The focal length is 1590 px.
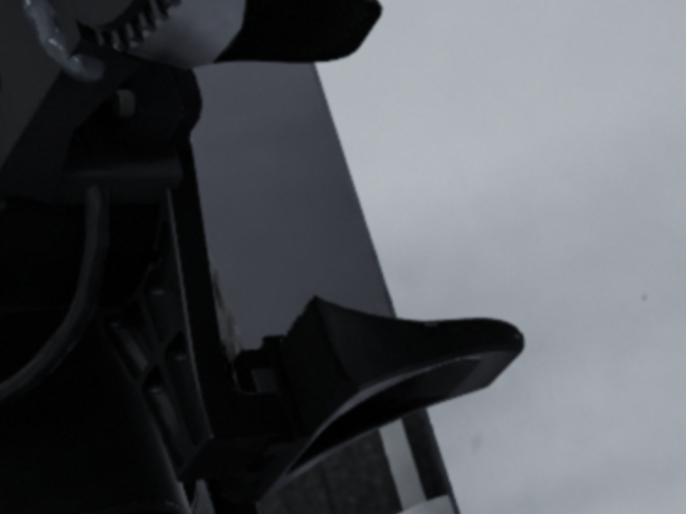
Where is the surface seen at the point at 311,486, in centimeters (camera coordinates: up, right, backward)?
(-20.4, -2.8, -140.8)

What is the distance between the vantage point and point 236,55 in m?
0.43

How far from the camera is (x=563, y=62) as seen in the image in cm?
74.2

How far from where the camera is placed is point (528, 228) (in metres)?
0.70

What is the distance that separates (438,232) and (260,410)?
0.38 m

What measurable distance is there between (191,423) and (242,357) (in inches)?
0.72

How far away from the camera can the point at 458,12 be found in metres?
0.76

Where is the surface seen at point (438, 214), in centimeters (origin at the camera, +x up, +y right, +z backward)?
(1.9, 4.3, -71.0)

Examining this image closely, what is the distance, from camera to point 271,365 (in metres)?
0.34

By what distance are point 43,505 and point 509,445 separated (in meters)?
0.26

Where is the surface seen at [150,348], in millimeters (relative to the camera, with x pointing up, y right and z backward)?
(-21, -43, -359)

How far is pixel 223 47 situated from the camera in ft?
0.97

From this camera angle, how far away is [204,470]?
1.107 ft

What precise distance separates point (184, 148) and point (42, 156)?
3.9 cm

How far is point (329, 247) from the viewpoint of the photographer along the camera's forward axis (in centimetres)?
122.4

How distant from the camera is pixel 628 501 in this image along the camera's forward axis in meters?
0.64
